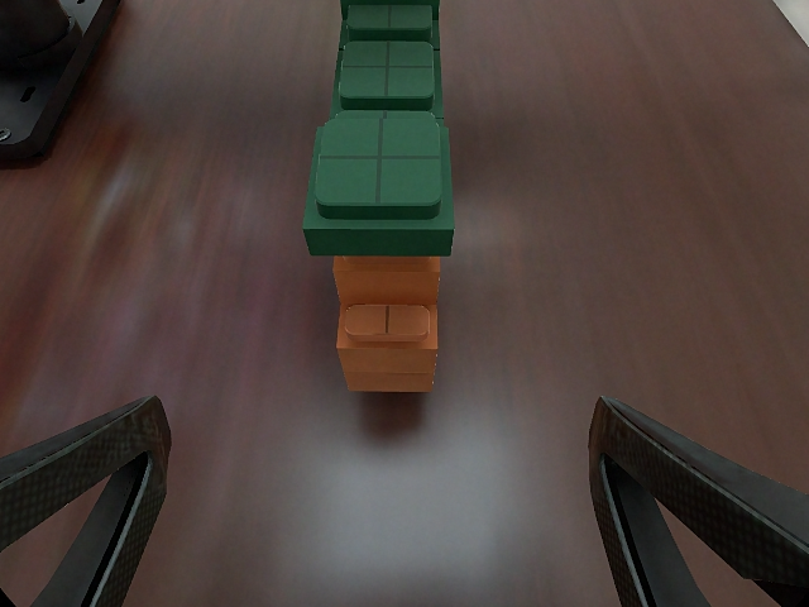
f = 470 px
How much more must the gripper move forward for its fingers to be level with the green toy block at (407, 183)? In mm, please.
16 mm

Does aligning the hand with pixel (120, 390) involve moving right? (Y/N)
N

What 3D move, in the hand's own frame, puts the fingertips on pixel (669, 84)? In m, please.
0.185 m to the right / 0.055 m up / 0.269 m forward

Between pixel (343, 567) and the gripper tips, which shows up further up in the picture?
the gripper tips

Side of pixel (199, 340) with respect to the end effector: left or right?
left

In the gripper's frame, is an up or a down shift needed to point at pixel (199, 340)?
down

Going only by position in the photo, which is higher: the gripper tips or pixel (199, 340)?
pixel (199, 340)

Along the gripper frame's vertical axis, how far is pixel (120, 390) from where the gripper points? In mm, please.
58 mm down

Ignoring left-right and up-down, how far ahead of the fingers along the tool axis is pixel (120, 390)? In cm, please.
8.5 cm

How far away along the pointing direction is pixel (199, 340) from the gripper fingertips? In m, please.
0.105 m

